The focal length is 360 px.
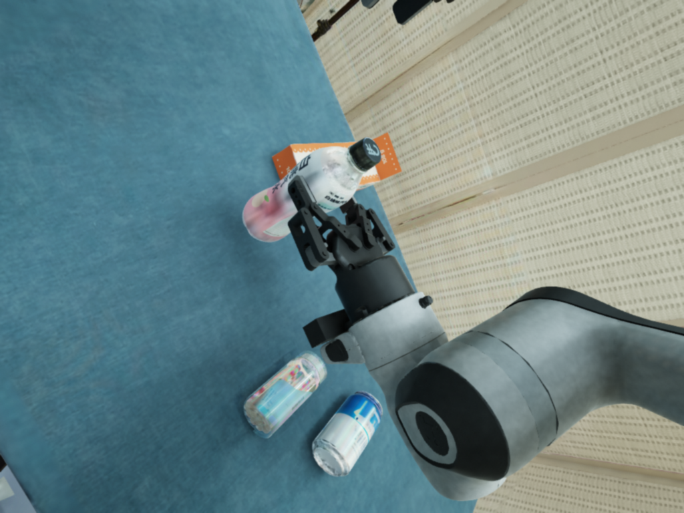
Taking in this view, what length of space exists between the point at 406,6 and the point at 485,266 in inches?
36.32

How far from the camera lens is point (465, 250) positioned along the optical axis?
1.187 m

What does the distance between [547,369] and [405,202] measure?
1.131m

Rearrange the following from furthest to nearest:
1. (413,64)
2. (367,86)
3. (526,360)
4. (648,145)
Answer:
(367,86), (413,64), (648,145), (526,360)

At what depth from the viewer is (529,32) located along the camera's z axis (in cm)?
100.3

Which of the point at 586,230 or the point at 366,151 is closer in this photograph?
the point at 366,151

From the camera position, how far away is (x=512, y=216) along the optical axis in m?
1.092

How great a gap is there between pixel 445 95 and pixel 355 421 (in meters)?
1.059

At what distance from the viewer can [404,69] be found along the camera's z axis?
124.2 cm

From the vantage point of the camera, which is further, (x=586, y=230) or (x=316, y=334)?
(x=586, y=230)

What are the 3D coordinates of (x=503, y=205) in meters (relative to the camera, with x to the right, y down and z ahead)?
(0.505, -0.159, 1.108)

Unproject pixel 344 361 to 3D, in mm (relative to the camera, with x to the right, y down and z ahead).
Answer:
(2, 111, 378)

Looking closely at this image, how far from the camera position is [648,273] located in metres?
0.885

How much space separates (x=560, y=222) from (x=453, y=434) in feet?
3.194

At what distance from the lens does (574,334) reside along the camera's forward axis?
0.853ft

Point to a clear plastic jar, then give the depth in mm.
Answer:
(302, 383), 471 mm

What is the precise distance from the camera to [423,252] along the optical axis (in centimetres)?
129.2

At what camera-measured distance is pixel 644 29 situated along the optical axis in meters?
0.860
